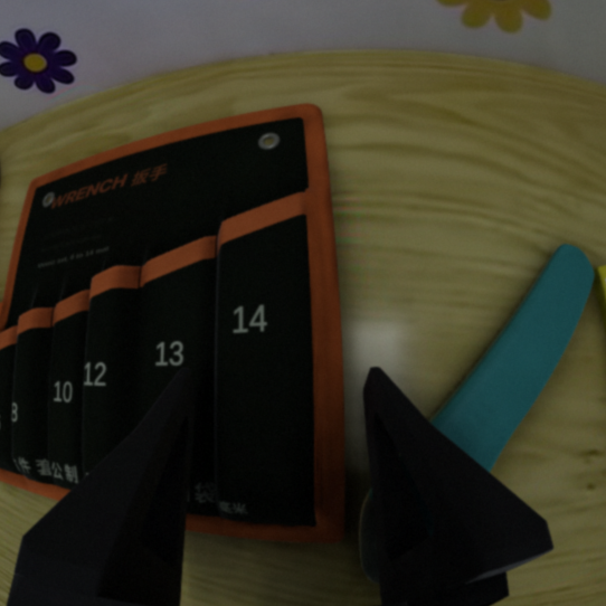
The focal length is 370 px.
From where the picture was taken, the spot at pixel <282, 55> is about 19.6 cm away.
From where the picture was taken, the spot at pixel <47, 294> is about 17.6 cm away.
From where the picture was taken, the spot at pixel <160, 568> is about 7.2 cm away.
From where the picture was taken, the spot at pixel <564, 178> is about 14.9 cm away.
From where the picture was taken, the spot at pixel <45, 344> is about 15.4 cm away.
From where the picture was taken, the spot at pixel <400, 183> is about 16.1 cm away.
